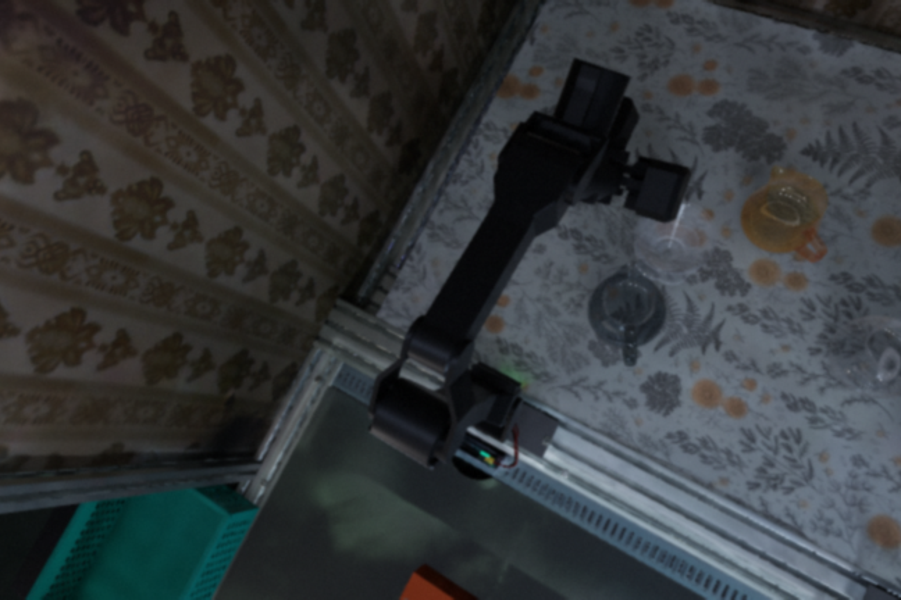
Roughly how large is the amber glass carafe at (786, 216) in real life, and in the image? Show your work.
Real size ~ 10.9 cm
Opposite edges: (778, 252), (798, 172)
Size in the image = sqrt((798 - 778)**2 + (252 - 172)**2) = 82 px
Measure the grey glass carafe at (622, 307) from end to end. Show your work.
Real size ~ 10.8 cm
Opposite edges: (599, 284), (654, 338)
Size in the image = sqrt((654 - 599)**2 + (338 - 284)**2) = 77 px
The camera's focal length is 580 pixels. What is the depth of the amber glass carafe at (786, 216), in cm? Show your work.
Depth = focal length * real size / size in the image = 580 * 10.9 / 82 = 77.1 cm
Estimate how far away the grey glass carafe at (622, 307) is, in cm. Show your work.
Depth = focal length * real size / size in the image = 580 * 10.8 / 77 = 81.4 cm
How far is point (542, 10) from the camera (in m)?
0.997
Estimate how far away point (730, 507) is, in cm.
77.1
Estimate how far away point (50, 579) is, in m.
0.874
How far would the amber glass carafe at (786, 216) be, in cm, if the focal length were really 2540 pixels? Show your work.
Depth = focal length * real size / size in the image = 2540 * 10.9 / 82 = 337.6 cm
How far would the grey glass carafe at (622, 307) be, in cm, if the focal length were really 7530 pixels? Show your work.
Depth = focal length * real size / size in the image = 7530 * 10.8 / 77 = 1056.2 cm
